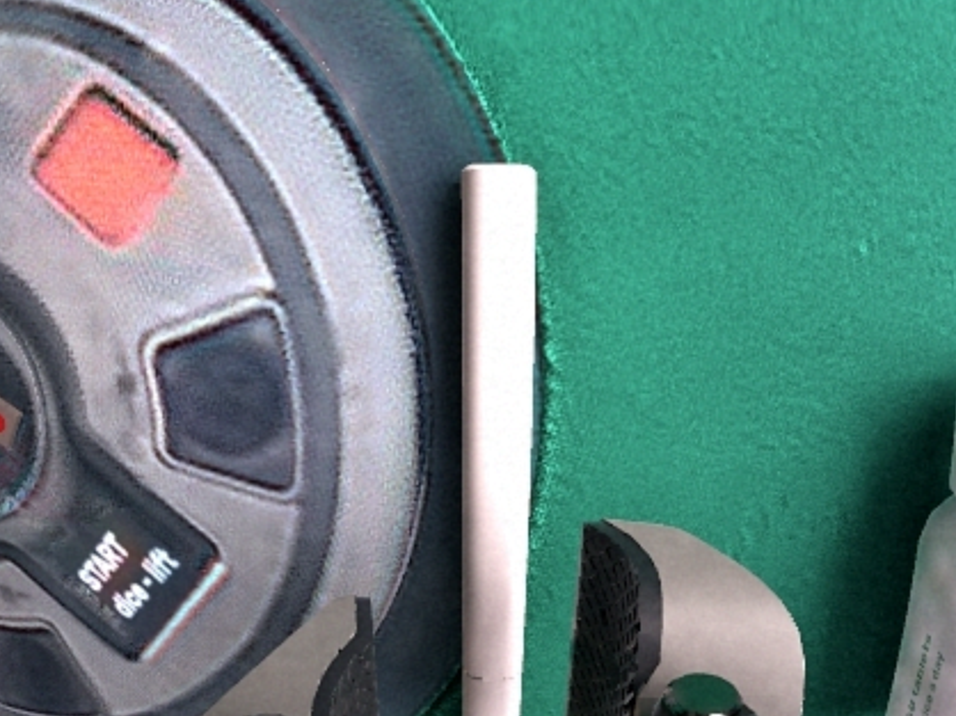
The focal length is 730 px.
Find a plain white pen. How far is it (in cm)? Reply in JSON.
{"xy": [502, 639], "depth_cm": 13.2}
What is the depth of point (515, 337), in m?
0.113
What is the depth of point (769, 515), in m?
0.136
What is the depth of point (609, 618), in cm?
9.1
